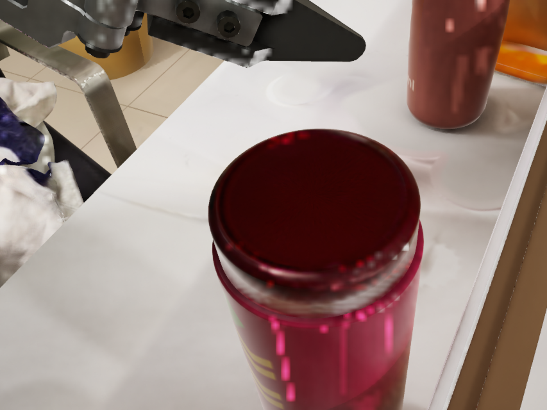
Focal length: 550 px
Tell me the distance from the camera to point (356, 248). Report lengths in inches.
Looks like 5 in.
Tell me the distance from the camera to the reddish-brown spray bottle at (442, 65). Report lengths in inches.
Looks like 15 in.
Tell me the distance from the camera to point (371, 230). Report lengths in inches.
Looks like 5 in.
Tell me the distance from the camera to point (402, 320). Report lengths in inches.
Looks like 6 in.
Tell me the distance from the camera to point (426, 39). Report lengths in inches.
Looks like 15 in.
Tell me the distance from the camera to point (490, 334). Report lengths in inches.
Looks like 7 in.
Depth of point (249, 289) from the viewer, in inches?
I'd estimate 6 in.
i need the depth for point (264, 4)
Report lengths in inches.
About 5 in from the camera.
